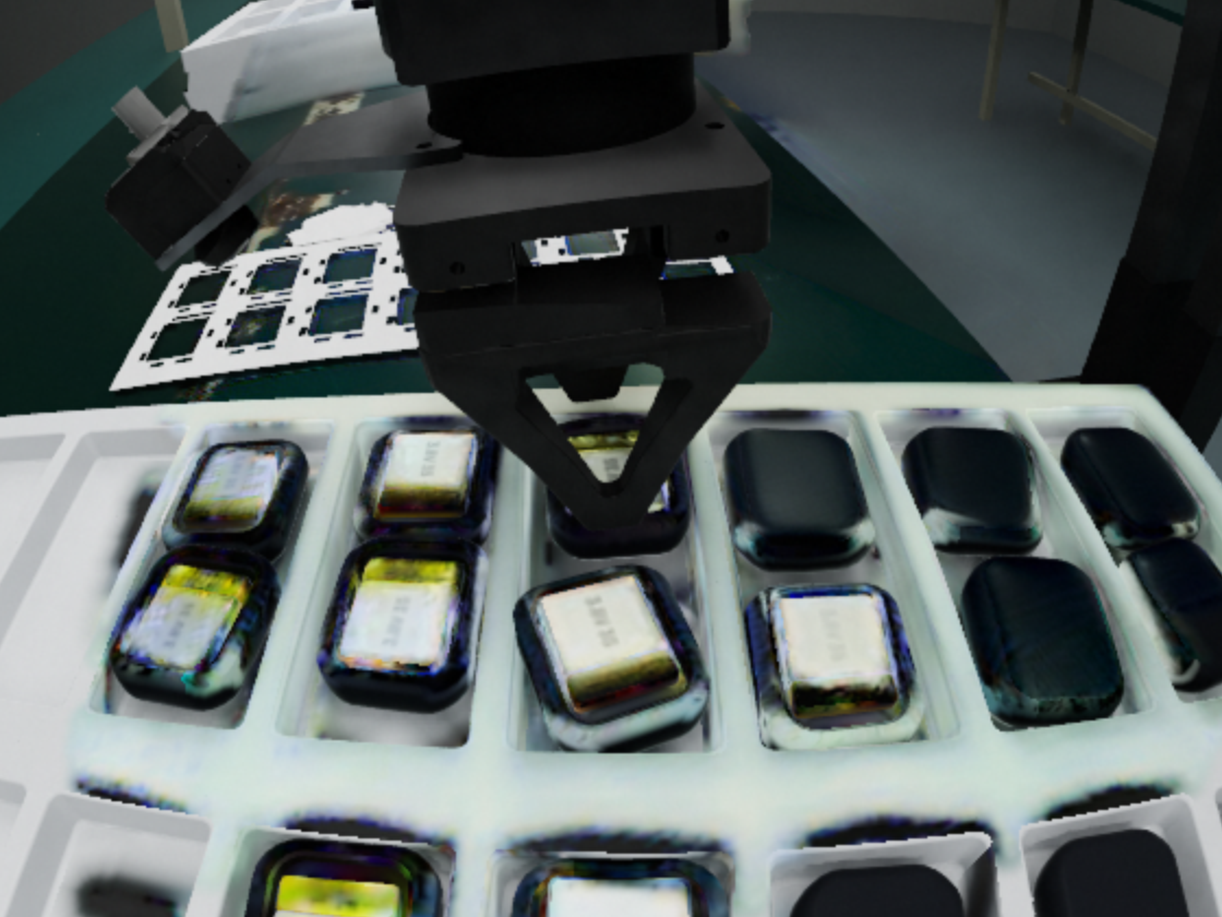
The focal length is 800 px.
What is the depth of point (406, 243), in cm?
12.9
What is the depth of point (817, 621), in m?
0.186
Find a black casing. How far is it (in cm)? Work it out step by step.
Pixel: (605, 634)
Opposite edges: (532, 689), (691, 631)
Size in the image = √((691 − 532)² + (689 − 631)²) = 169 px
Actual size ≈ 4.0 cm
Depth = focal length × actual size ÷ size in the image = 800 × 4.0 ÷ 169 = 18.9 cm
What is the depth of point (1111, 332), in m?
0.682
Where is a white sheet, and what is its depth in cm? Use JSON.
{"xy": [230, 298], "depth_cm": 36.4}
